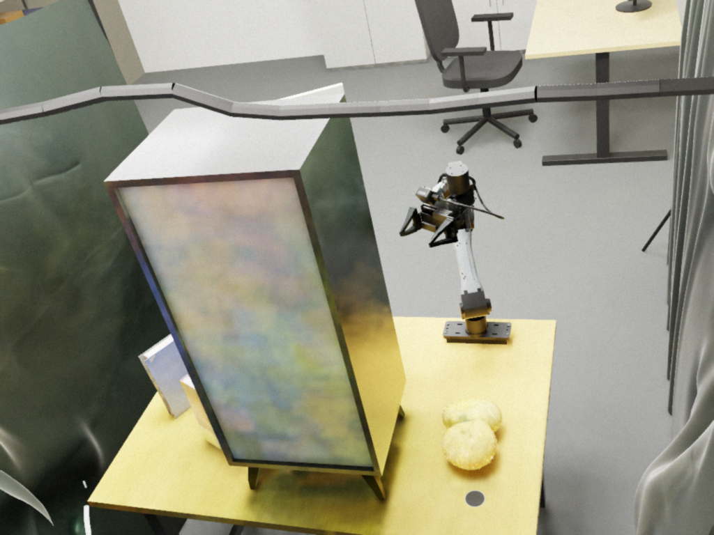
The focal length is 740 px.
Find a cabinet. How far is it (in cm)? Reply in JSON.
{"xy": [284, 332], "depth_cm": 154.1}
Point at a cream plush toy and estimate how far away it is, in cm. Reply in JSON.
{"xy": [480, 426], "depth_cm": 182.8}
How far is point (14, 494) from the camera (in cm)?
173.7
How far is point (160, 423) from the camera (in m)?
2.20
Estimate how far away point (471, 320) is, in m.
2.17
